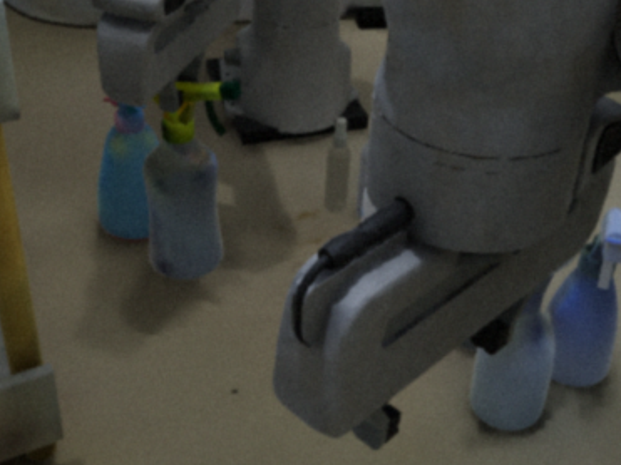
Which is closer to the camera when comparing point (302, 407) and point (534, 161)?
point (534, 161)

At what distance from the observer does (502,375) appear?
0.89 m

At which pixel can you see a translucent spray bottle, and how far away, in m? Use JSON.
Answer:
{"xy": [189, 204], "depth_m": 0.980}

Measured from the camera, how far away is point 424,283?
41.0 centimetres

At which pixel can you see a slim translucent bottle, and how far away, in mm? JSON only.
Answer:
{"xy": [340, 184], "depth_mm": 1159}

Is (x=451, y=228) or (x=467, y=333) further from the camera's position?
(x=467, y=333)

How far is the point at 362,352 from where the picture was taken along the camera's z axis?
1.306ft

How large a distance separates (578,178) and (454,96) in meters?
0.08

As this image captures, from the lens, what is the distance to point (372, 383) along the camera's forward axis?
0.42 metres

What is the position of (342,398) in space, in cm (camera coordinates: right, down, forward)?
(1.3, 6.6, 40.4)

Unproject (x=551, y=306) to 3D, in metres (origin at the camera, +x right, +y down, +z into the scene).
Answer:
(0.229, 0.071, 0.962)

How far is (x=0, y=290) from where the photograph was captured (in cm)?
76.1

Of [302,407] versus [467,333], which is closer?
[302,407]

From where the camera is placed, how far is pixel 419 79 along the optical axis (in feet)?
1.23

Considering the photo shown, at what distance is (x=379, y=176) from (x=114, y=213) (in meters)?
0.73

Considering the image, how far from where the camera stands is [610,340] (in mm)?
951

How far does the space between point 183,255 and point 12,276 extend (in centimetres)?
27.6

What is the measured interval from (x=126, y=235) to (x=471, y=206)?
0.77 metres

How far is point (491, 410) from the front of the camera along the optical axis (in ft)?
3.02
